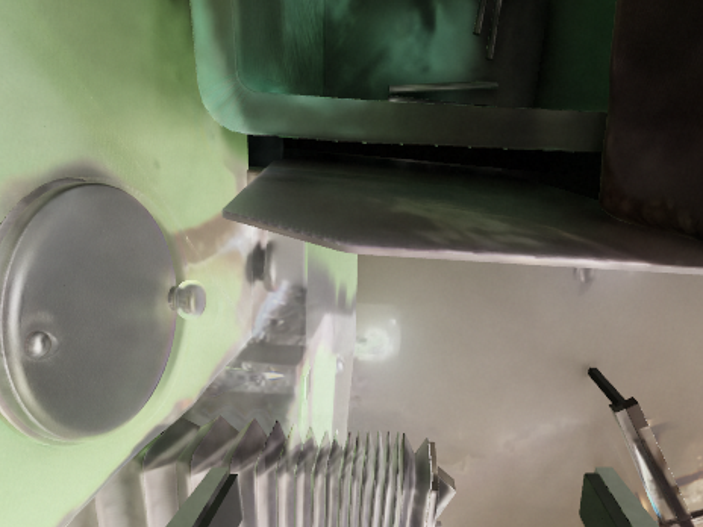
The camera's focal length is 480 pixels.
The guard plate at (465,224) is how far from the camera? Answer in metres. Reply in plain English.

Relative to the camera, the guard plate sits at a depth of 0.164 metres.

do i go right to grab the round grey cap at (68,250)?

no

What's the image-vertical offset of the guard plate from the gripper's line in the wrist camera? Answer in metres. Reply in plain English.

The gripper's vertical error to the guard plate, expressed in its own frame, is 0.057 metres up.

What move in the plane perpendicular to the gripper's axis makes the tool tip face the point at (167,506) head-on? Answer in metres. Reply in plain English.

The alignment correction needed for the point at (167,506) in the gripper's own frame is 0.156 metres left and 0.130 metres down.

Estimate the distance from the fingertips to the point at (99,246). Answer in metres. Reply in plain English.

The point at (99,246) is located 0.169 metres from the end effector's fingertips.

